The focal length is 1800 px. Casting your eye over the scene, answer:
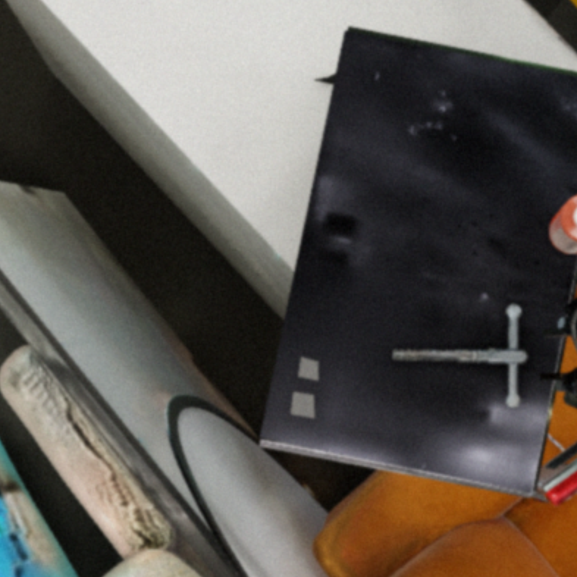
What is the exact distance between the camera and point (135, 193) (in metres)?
3.392

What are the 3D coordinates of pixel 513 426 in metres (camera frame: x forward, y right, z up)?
(1.992, 0.249, -0.153)

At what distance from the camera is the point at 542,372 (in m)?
1.995

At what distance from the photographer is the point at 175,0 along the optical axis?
7.677 ft

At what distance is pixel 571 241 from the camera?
189.5cm

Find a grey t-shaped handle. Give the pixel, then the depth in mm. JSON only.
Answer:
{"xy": [505, 356], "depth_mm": 1991}

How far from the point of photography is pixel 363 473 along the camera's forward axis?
10.902 ft

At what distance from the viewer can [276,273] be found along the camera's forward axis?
258.8 centimetres

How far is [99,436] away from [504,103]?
78.7cm

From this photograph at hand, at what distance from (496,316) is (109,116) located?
1.189m

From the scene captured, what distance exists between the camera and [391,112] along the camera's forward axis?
2.027 meters

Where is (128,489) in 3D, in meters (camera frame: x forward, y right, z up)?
(2.434, -0.215, -0.271)

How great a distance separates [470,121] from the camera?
202.2 centimetres
